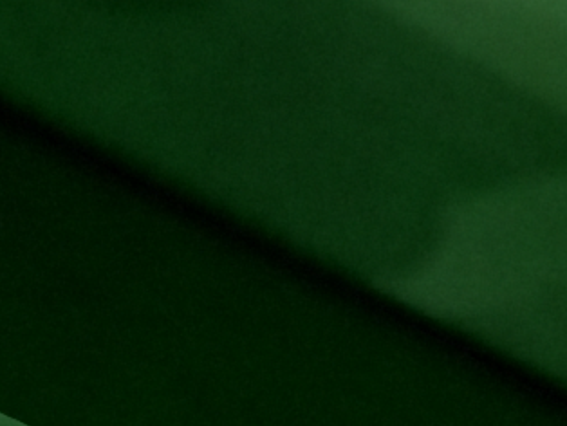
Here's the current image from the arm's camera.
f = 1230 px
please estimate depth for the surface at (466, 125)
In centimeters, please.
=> From the viewpoint of this photo, the surface at (466, 125) is 21.2 centimeters away.
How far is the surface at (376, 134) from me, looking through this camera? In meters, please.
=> The surface at (376, 134) has a depth from the camera of 0.213 meters.
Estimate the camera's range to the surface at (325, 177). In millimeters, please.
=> The range from the camera to the surface at (325, 177) is 217 millimeters.
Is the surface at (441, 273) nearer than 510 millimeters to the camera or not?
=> Yes
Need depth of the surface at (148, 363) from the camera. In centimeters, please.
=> The camera sees the surface at (148, 363) at a depth of 17.6 centimeters.
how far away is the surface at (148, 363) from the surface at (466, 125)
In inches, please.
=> The straight-line distance between the surface at (466, 125) and the surface at (148, 363) is 2.8 inches.
